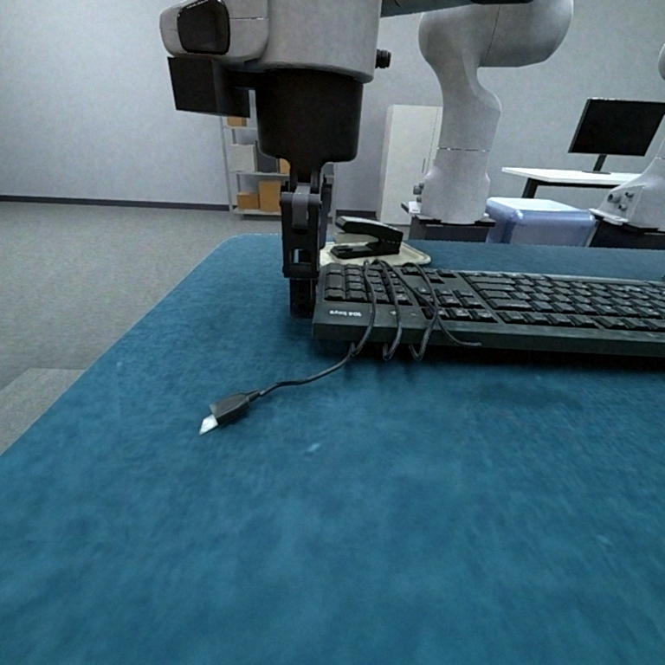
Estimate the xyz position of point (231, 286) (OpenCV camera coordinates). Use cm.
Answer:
(-12.1, -5.6, 38.4)

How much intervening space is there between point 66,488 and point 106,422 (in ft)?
0.147

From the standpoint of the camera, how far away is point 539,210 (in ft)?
2.450

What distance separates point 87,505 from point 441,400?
215 millimetres

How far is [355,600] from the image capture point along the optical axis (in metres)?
0.129

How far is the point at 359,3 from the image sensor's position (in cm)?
17.7

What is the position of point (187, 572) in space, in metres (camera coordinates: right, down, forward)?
(-0.061, 0.101, 0.135)

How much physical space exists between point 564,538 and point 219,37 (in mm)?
323

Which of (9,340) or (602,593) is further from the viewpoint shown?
(9,340)

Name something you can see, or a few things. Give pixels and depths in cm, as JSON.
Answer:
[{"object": "black stapler", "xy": [371, 235], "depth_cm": 46.9}, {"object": "black keyboard cable", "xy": [235, 404], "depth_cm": 20.2}]

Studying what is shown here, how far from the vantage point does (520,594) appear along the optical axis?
0.133m

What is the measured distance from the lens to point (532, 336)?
0.801 feet

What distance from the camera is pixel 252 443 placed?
192mm

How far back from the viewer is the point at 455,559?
0.143 meters

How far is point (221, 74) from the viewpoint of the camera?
19.7 centimetres

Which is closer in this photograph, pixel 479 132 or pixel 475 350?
pixel 475 350

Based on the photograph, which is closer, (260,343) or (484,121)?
(260,343)

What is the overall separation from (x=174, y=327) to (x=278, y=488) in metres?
0.197
